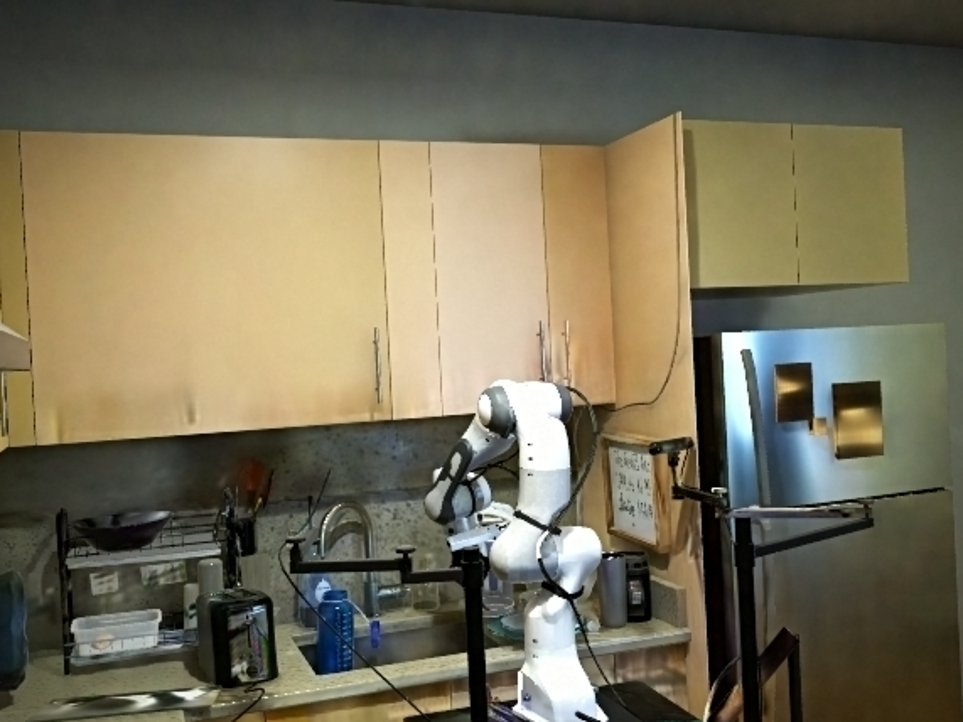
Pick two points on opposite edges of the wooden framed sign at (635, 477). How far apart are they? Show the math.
Real size ≈ 31.8 cm
Endpoints: (633, 433), (640, 546)
Size in pixels = √((640 - 633)² + (546 - 433)²) = 113 px
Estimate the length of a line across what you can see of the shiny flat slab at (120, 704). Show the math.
Real size ≈ 39.2 cm
Endpoints: (37, 712), (217, 695)
Size in pixels = √((217 - 37)² + (712 - 695)²) = 181 px
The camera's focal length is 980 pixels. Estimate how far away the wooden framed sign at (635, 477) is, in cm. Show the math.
Depth = focal length × real size / size in pixels = 980 × 31.8 / 113 = 275.8 cm
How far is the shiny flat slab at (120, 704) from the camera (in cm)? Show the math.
Depth = focal length × real size / size in pixels = 980 × 39.2 / 181 = 212.2 cm
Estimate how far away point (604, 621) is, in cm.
261.9
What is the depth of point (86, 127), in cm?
268.1
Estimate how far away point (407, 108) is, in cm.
298.9
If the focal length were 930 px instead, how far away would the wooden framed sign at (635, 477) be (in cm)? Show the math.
Depth = focal length × real size / size in pixels = 930 × 31.8 / 113 = 261.7 cm
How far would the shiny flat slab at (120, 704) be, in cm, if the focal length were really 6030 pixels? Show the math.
Depth = focal length × real size / size in pixels = 6030 × 39.2 / 181 = 1305.9 cm
